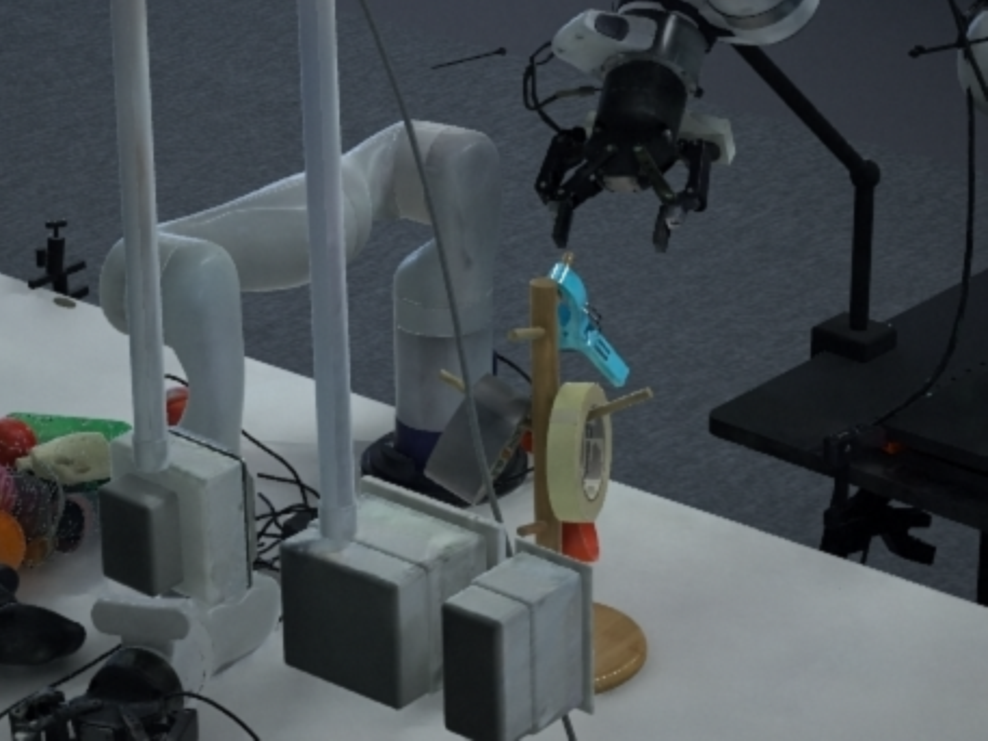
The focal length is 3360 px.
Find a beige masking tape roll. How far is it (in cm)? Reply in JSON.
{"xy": [580, 456], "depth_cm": 276.6}
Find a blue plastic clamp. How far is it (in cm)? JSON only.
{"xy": [573, 320], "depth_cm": 281.4}
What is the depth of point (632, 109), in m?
2.910
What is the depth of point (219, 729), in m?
2.790
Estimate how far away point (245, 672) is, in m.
2.877
